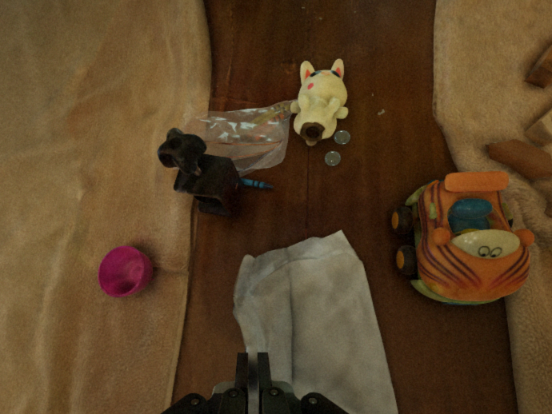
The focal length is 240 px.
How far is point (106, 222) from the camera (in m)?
0.339
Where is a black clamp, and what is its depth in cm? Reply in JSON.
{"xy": [178, 149], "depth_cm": 21.1}
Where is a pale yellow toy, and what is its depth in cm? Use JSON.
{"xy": [322, 97], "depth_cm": 29.4}
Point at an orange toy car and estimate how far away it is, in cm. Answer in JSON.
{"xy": [458, 249], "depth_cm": 20.5}
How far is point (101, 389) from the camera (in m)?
0.279
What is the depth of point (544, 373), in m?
0.211
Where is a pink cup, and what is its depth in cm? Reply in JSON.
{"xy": [122, 277], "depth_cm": 30.9}
